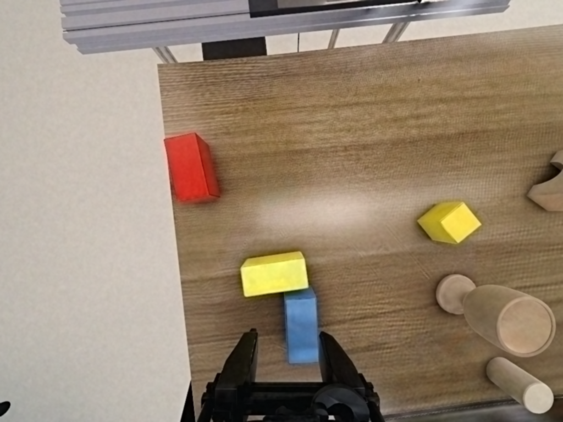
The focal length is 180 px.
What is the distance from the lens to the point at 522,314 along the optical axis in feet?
0.51

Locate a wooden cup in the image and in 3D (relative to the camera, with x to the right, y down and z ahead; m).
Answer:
(498, 317), at (0.169, 0.083, 0.140)

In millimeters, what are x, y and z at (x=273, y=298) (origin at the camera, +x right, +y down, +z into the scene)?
(-9, 95, 197)

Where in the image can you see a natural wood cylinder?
(512, 377)

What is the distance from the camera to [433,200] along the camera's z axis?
0.20 m

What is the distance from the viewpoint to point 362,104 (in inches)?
7.81

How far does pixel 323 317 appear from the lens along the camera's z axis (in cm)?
19.7

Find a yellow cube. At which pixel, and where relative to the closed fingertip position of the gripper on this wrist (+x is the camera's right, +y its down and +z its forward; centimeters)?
(448, 226), offset (15.2, -9.6, 2.0)

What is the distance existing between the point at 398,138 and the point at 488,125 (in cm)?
10.1

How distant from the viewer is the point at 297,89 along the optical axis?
0.20 m

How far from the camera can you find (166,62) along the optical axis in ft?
1.23

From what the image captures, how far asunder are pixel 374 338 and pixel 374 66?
300 mm

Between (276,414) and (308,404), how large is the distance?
2.5 centimetres

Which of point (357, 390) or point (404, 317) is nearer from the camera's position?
point (357, 390)

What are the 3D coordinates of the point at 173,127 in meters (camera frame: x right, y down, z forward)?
(-0.118, -0.092, 0.196)

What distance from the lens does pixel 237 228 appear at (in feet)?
0.65

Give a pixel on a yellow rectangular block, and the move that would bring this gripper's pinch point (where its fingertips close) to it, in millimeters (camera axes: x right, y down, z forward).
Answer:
(285, 266), offset (-2, -59, 19)

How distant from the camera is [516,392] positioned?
172 mm

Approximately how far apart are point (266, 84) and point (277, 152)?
0.247 ft

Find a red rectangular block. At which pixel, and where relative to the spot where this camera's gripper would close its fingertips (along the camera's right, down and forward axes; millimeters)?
[199,182], offset (-81, -136, 16)

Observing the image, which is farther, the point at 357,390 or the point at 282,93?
the point at 282,93

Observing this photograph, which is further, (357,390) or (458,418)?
(458,418)
